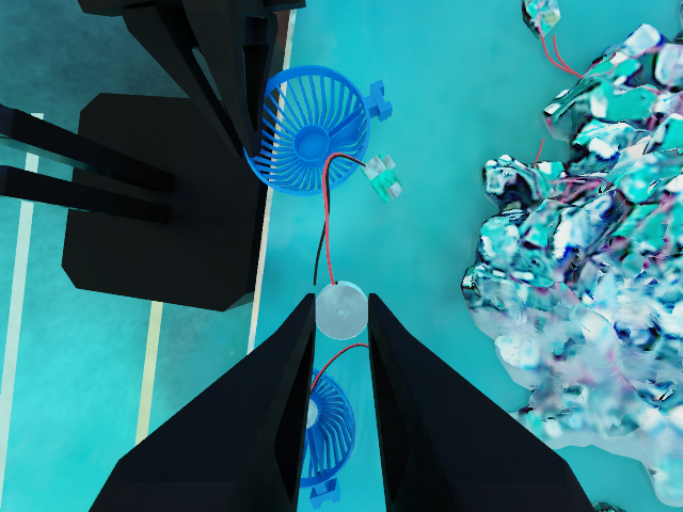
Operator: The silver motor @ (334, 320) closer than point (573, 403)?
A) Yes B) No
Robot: A)
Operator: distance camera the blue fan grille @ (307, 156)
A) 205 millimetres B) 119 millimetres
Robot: A)
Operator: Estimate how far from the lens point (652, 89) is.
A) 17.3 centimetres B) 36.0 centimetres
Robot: A)
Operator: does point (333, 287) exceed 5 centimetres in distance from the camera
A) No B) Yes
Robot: B)
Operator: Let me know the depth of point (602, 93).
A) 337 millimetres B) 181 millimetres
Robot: B)
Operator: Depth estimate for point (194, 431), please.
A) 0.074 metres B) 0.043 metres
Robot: B)
